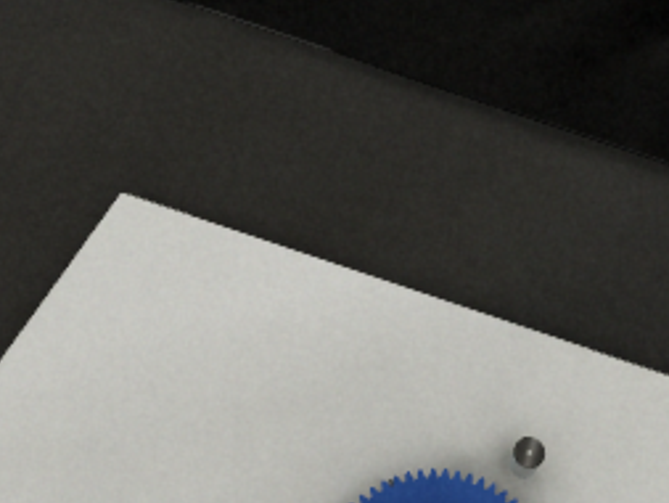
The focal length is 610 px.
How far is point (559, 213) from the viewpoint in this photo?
198 mm

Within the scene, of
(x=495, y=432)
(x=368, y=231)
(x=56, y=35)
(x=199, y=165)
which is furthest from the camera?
(x=56, y=35)

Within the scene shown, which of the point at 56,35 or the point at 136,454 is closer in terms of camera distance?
the point at 136,454

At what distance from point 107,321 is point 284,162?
7.7cm

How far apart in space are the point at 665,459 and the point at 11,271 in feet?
0.694

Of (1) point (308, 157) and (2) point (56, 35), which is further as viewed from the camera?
(2) point (56, 35)

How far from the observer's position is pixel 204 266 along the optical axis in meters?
0.207

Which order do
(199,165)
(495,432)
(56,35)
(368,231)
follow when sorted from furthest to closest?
(56,35), (199,165), (368,231), (495,432)

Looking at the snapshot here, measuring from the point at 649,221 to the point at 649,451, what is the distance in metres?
0.078

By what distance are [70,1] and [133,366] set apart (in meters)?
0.173

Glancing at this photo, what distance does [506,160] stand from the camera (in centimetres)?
21.2

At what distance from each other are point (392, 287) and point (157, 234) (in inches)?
3.14

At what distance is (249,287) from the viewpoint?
200mm

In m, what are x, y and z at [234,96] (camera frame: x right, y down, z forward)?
(-0.035, -0.058, 0.248)

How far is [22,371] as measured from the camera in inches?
7.93

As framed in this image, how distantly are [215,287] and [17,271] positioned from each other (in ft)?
0.228

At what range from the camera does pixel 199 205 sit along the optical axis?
227mm

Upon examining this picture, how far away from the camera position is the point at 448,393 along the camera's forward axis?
0.562ft

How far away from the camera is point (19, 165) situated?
24.9 centimetres

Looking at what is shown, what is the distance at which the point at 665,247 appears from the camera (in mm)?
184

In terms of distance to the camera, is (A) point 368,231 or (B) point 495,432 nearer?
(B) point 495,432

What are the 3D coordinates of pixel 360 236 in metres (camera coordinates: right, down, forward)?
(0.011, -0.005, 0.208)

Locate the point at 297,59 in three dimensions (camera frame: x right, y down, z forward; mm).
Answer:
(-12, -75, 252)
